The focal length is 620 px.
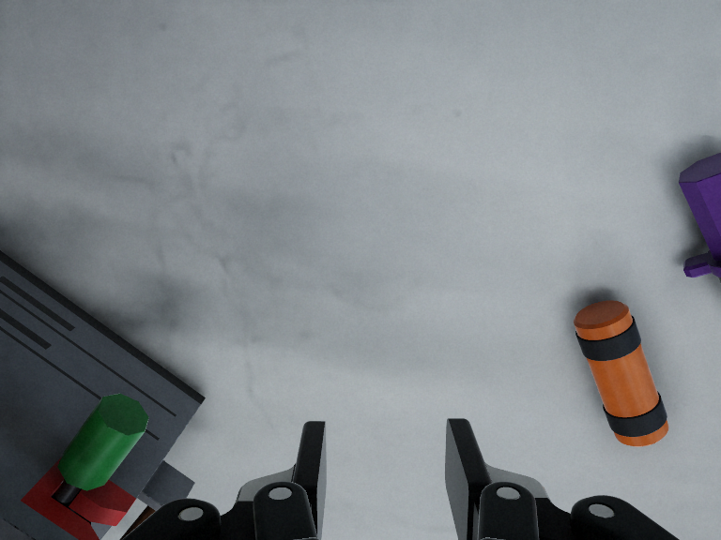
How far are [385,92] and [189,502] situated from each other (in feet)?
0.520

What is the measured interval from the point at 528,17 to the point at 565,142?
0.152 ft

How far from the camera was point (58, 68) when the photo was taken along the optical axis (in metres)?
0.244

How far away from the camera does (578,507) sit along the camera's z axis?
0.432 feet

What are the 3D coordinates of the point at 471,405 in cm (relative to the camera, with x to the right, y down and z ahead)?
(4.8, 5.9, 27.0)

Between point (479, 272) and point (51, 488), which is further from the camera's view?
point (479, 272)

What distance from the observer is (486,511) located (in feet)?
0.427

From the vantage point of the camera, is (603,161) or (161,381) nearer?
(603,161)

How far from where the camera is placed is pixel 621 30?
0.708 ft

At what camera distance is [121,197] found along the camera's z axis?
0.848 feet

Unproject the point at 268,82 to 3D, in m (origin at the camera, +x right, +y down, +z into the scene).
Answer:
(-0.035, -0.071, 0.236)

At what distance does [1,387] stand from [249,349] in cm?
9.5

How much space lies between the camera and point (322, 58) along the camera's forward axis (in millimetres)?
231

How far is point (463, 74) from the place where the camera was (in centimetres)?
22.7

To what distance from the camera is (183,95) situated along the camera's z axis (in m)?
0.241

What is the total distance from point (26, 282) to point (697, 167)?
0.876 feet

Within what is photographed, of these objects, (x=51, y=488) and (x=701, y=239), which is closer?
(x=51, y=488)
